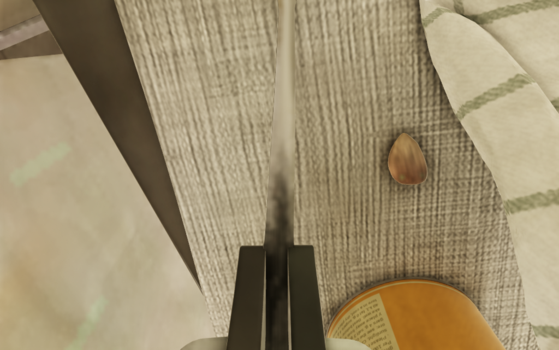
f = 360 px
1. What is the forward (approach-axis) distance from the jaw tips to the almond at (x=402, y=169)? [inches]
2.1 in
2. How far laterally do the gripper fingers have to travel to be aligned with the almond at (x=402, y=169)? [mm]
52 mm to the right
